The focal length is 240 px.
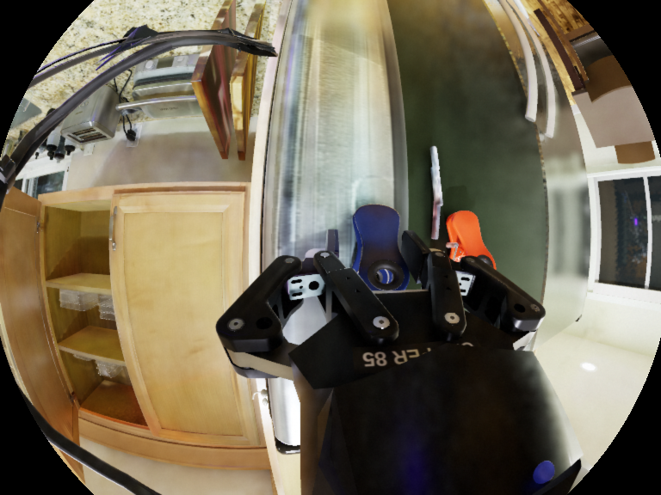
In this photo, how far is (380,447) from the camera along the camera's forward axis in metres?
0.028

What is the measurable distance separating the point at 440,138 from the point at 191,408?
36.17 inches

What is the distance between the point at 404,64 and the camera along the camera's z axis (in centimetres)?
18.6

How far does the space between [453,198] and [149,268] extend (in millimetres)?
704

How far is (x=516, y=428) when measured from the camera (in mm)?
20

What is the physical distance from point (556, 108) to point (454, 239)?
0.611 meters

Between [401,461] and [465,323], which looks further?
[465,323]

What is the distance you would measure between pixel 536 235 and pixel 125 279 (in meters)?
0.955

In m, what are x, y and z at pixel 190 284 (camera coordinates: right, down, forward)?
(-0.378, 0.101, 0.555)

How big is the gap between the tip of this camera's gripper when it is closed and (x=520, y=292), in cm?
10.7

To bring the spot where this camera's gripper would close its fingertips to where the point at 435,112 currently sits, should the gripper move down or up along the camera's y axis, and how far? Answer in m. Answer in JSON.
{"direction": "up", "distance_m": 0.134}

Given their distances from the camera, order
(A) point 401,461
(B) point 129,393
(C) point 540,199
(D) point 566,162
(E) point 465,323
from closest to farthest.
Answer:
(A) point 401,461
(E) point 465,323
(C) point 540,199
(D) point 566,162
(B) point 129,393

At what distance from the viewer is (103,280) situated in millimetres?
600

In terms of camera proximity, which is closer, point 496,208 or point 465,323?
point 465,323

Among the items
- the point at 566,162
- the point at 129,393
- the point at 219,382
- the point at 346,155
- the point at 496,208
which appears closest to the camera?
the point at 346,155

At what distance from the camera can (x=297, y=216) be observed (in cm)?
16.7

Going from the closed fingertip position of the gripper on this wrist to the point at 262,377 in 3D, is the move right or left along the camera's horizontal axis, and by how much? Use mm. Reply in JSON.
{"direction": "left", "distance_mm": 55}

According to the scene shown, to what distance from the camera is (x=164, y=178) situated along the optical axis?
78.3 cm

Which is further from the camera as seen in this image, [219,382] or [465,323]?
[219,382]

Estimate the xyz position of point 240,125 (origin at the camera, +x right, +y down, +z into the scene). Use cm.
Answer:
(-24.0, -32.4, 54.0)

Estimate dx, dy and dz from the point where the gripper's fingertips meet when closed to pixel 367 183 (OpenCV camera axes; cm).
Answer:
(0.1, -4.6, 1.2)

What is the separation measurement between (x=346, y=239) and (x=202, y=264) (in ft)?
1.722

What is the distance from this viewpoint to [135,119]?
27.30 inches

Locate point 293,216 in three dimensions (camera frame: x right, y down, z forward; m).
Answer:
(-0.026, -0.023, 0.167)

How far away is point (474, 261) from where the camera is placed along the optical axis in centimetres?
11.3

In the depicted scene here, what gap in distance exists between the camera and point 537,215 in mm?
280

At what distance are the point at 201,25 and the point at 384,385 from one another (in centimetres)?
85.2
